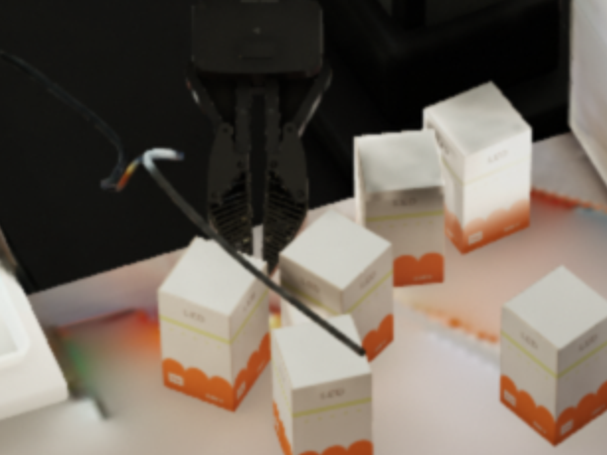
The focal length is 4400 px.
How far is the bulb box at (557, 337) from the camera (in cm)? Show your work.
Real size ≈ 10.9 cm
Endpoints: (553, 445), (561, 265)
Size in the image = √((561 − 553)² + (445 − 265)²) = 180 px
Distance from the camera = focal length × real size / size in the image = 4400 × 10.9 / 180 = 266.4 cm
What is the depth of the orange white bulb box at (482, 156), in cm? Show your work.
Real size ≈ 9.9 cm
Endpoints: (469, 91), (500, 238)
Size in the image = √((500 − 469)² + (238 − 91)²) = 150 px
Distance from the camera = focal length × real size / size in the image = 4400 × 9.9 / 150 = 290.4 cm
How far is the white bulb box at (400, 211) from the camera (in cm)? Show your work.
Real size ≈ 9.9 cm
Endpoints: (397, 132), (403, 286)
Size in the image = √((403 − 397)² + (286 − 132)²) = 154 px
Distance from the camera = focal length × real size / size in the image = 4400 × 9.9 / 154 = 282.9 cm
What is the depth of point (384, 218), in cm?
268.2
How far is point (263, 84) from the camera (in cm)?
271.6
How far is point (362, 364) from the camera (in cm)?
257.2
